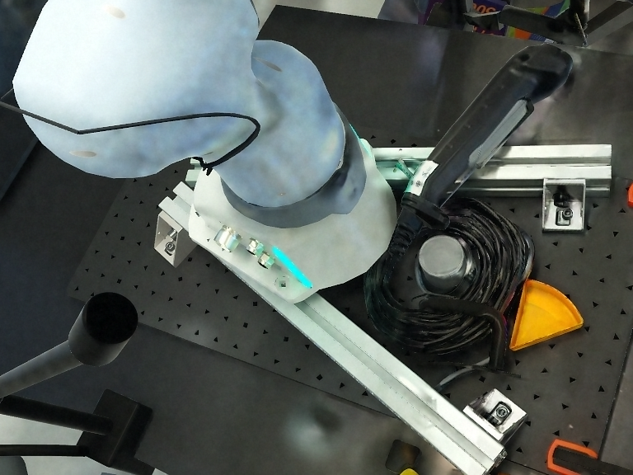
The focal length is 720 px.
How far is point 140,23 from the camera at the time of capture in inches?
14.95

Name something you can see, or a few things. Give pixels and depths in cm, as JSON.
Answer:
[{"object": "orange wedge tray", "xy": [543, 323], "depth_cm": 68.0}, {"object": "short grey cylinder", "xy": [433, 264], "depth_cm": 67.8}]

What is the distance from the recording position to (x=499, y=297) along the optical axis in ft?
2.205

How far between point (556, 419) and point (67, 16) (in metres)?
0.518

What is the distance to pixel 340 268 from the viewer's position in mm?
683

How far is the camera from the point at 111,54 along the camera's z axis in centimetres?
37.6

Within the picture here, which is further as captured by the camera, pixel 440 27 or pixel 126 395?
pixel 440 27

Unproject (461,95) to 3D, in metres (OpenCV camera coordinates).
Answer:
(0.168, -0.164, 0.835)

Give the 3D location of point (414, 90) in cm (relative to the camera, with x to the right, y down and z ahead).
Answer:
(11.7, -17.4, 85.7)

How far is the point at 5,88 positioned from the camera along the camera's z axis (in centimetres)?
90.6

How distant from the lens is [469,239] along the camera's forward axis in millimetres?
715

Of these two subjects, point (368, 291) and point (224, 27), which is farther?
point (368, 291)

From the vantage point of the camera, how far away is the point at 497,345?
2.155 feet

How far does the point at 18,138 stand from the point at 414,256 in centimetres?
56.5

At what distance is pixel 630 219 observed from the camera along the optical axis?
0.706m

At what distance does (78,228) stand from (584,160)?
0.608 metres

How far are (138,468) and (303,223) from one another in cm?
36.0

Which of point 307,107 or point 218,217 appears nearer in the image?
point 307,107
